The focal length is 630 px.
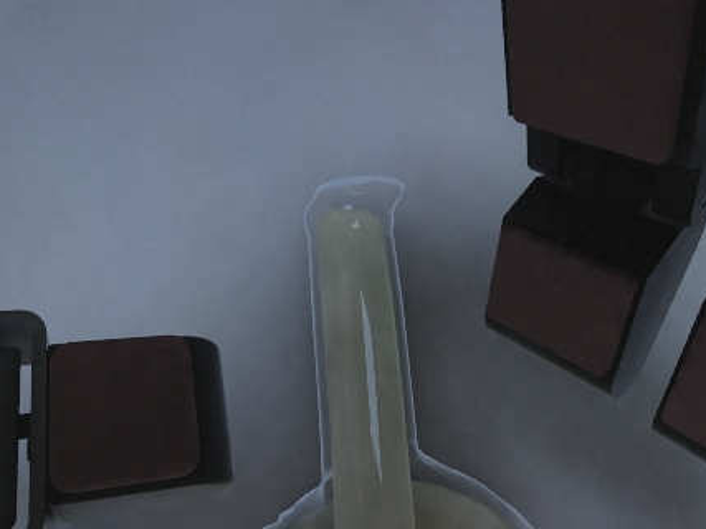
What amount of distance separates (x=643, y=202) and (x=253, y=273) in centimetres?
14.0

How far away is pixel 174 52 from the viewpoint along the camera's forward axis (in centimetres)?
22.5

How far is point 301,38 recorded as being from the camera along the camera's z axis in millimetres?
216

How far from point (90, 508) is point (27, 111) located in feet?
0.62

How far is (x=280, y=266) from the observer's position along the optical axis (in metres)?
0.21

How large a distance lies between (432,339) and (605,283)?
0.11 m

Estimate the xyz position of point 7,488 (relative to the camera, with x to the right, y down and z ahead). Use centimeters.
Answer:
(-4.9, 3.2, 8.9)

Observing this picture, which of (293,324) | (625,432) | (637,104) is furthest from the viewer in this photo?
(293,324)

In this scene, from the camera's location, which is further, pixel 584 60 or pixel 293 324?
pixel 293 324

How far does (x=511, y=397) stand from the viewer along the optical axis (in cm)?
19.5

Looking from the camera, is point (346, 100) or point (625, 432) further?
point (346, 100)

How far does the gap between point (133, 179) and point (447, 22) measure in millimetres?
121

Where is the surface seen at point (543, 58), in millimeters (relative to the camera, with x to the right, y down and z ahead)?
(26, -28, 86)

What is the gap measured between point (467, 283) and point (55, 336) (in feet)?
0.48

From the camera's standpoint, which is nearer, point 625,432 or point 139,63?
point 625,432

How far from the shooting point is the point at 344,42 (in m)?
0.21

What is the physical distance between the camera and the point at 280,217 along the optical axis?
0.21 m

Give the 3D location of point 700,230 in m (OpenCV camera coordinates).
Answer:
(0.057, -0.006, 0.105)

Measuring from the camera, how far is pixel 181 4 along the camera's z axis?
226 mm

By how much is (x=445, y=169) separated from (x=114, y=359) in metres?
0.13

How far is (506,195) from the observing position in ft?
0.65

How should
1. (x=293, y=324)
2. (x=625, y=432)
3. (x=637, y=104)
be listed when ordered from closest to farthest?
(x=637, y=104)
(x=625, y=432)
(x=293, y=324)

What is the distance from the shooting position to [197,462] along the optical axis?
0.09 meters
